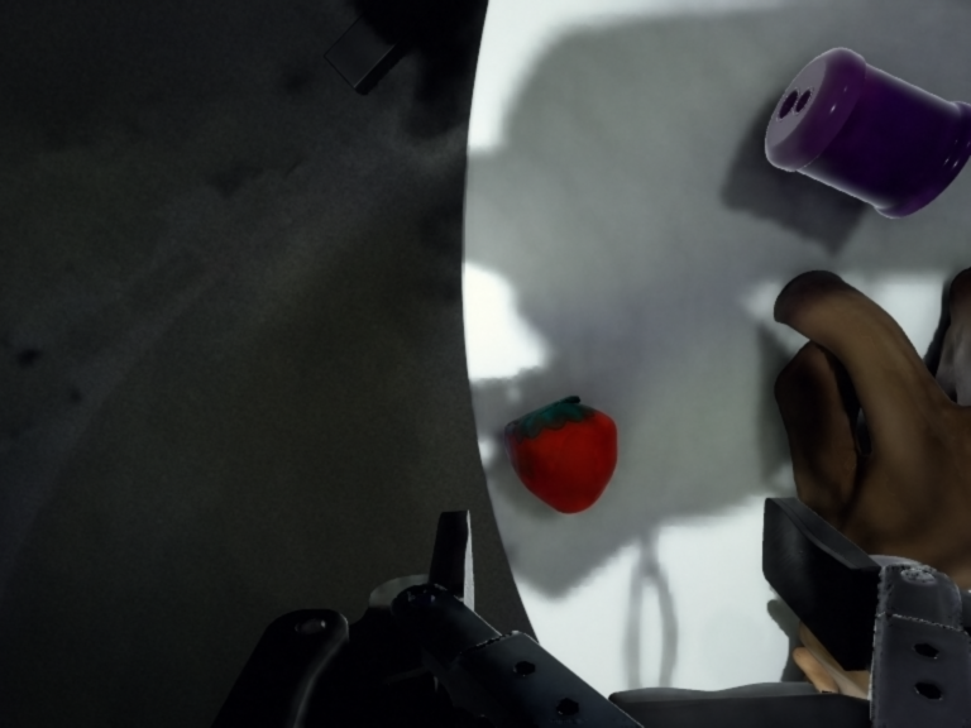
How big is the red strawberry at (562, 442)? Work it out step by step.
True span ≈ 4.9 cm
Edge pixels: (545, 405), (591, 506)
Span in pixels = sqrt((591 - 545)^2 + (506 - 405)^2) = 111 px
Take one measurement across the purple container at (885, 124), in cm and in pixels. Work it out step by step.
True span ≈ 4.6 cm
Edge pixels: (847, 118), (957, 175)
Span in pixels = sqrt((957 - 847)^2 + (175 - 118)^2) = 124 px
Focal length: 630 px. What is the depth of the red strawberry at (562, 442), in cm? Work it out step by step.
Distance from the camera = focal length * true span / span in pixels = 630 * 4.9 / 111 = 27.8 cm
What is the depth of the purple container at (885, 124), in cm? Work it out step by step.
Distance from the camera = focal length * true span / span in pixels = 630 * 4.6 / 124 = 23.4 cm
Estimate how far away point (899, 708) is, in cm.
7.6
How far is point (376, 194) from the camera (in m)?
0.980
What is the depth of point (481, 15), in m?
0.929
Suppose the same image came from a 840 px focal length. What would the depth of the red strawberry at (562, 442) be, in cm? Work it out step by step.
Distance from the camera = focal length * true span / span in pixels = 840 * 4.9 / 111 = 37.1 cm
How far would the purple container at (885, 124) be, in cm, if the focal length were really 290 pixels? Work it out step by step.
Distance from the camera = focal length * true span / span in pixels = 290 * 4.6 / 124 = 10.8 cm
